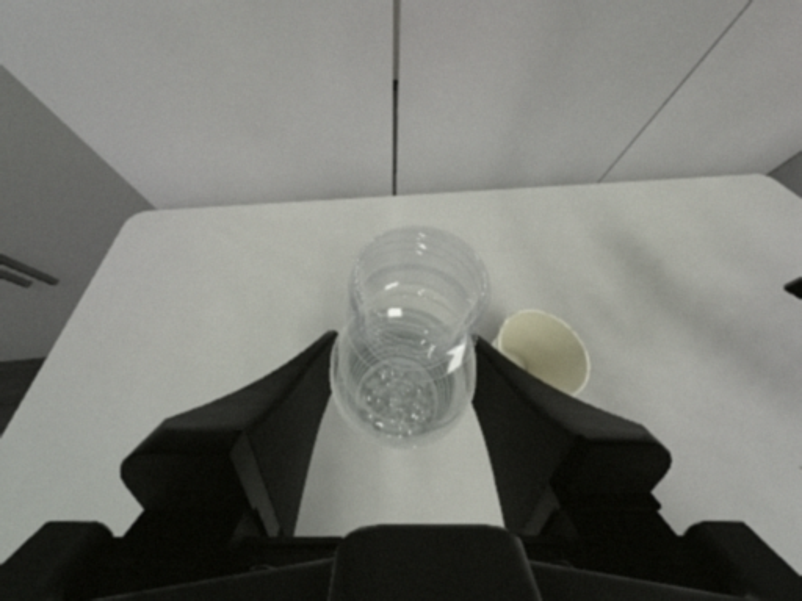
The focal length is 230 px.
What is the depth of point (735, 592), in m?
0.044
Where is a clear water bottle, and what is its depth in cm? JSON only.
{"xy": [425, 313], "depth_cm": 11.7}
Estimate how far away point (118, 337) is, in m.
0.280
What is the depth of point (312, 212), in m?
0.392
